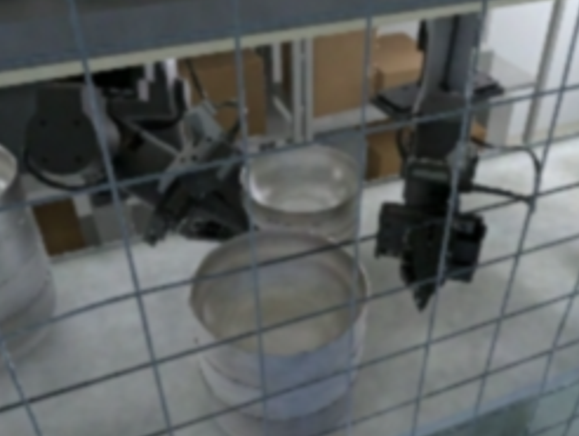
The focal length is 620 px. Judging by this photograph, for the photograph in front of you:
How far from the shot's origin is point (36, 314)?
563 mm

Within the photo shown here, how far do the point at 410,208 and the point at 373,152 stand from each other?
1.896m

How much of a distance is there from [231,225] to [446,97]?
0.260m

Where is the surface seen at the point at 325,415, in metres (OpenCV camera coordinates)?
(0.028, 0.149, 0.467)

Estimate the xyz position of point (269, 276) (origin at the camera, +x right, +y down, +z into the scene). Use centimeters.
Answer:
(-1.6, 5.0, 52.4)

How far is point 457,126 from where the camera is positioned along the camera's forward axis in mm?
602

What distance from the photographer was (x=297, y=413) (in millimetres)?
452

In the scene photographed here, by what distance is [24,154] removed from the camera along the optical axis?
49.9cm

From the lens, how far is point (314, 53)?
206.7 centimetres

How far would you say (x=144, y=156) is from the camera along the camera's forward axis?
561 mm

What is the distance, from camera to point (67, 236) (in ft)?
7.175

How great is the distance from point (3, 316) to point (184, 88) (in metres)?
0.341

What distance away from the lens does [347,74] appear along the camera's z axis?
7.120ft

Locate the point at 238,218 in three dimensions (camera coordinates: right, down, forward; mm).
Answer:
(-46, 0, 575)

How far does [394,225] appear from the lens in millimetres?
589

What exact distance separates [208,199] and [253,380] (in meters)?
0.188
